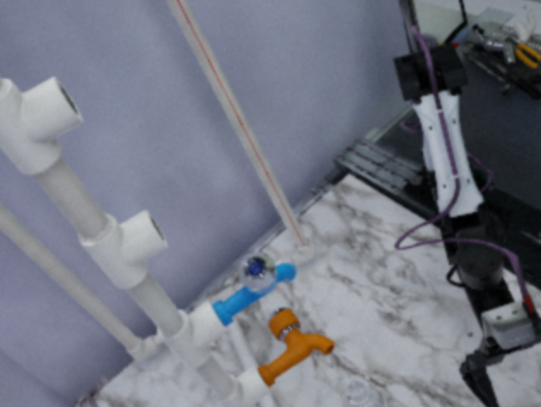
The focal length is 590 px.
Please report the distance between the lens and the spot at pixel (x=415, y=349). Use a full sentence. Answer: The distance between the lens and the spot at pixel (x=415, y=349) is 1014 mm.
State how much farther from the camera the spot at pixel (x=258, y=219) is than the spot at pixel (x=57, y=112). Use a full sentence. Answer: With the spot at pixel (x=57, y=112) set to zero depth, the spot at pixel (x=258, y=219) sits at 912 mm.
Where along the depth axis is the spot at pixel (x=442, y=264), counting from the camera? Use a full sentence. Answer: The spot at pixel (x=442, y=264) lies at roughly 1102 mm from the camera.
Is the spot at pixel (x=444, y=265) at less than 600 mm from the camera? Answer: No
The spot at pixel (x=287, y=41) is how far from the camera? Use a full sentence. Answer: Measured from the camera, the spot at pixel (x=287, y=41) is 1152 mm away.
